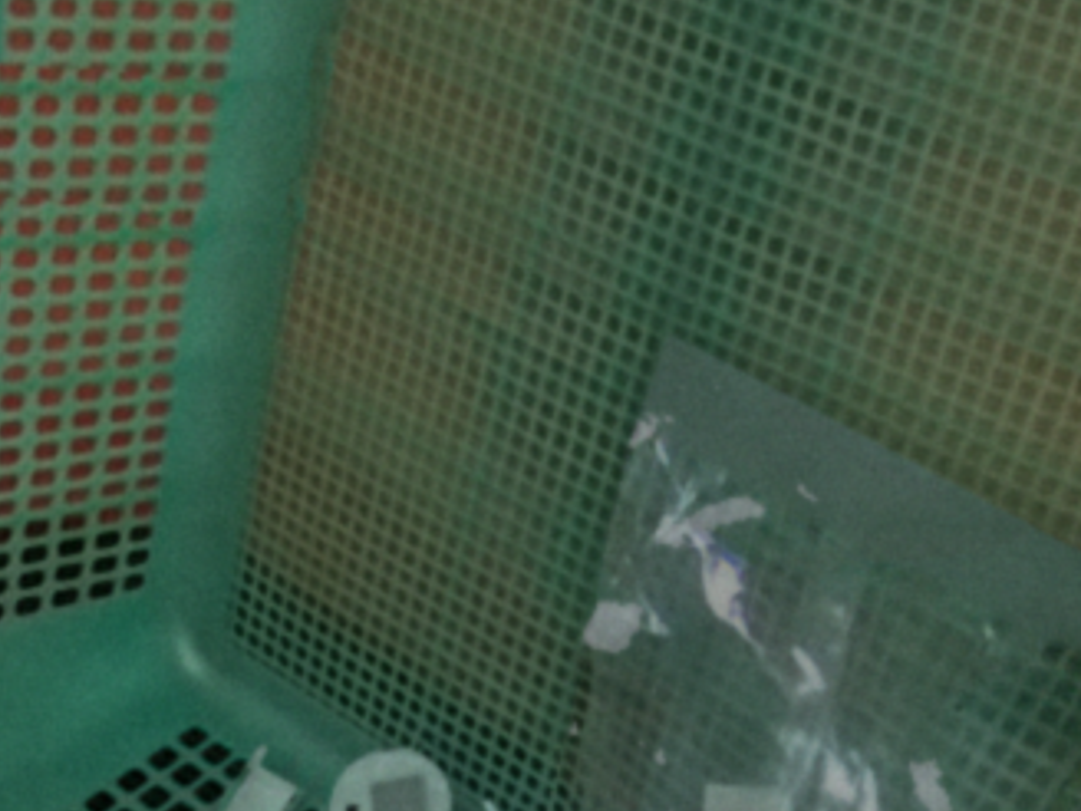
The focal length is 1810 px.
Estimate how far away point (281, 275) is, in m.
0.56
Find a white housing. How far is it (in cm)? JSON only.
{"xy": [407, 809], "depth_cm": 57.3}
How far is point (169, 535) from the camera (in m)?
0.59
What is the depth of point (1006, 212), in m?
0.44
